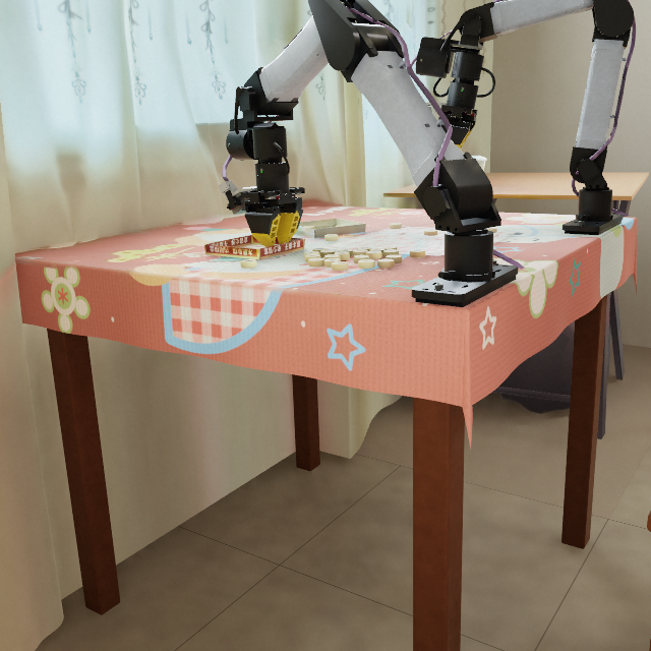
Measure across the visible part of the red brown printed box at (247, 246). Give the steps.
Real size ≈ 16.4 cm
Edges: (205, 244), (297, 250)
Size in pixels = √((297 − 205)² + (250 − 244)²) = 92 px
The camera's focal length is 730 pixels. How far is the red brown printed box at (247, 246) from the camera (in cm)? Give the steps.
Distance = focal length × real size / size in pixels = 730 × 16.4 / 92 = 130.1 cm
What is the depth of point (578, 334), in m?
1.611
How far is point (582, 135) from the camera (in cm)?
137.9
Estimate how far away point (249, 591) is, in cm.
161.5
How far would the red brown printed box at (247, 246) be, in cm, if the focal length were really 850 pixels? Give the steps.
Distance = focal length × real size / size in pixels = 850 × 16.4 / 92 = 151.5 cm
